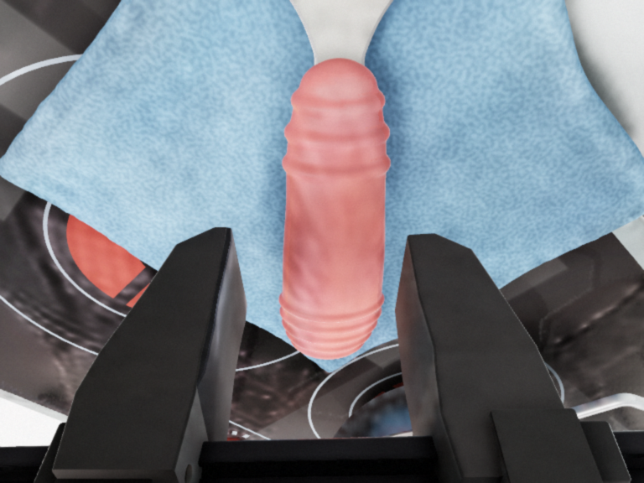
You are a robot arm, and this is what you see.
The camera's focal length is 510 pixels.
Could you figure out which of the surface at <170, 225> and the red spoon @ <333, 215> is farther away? It would be the surface at <170, 225>.
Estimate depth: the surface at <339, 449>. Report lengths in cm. Its depth is about 6.9 cm.
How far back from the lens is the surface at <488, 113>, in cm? The depth is 9.6 cm.
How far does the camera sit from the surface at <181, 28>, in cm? Depth: 8.6 cm.
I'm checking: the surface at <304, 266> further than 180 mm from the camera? no
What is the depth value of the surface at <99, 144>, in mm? About 101 mm.
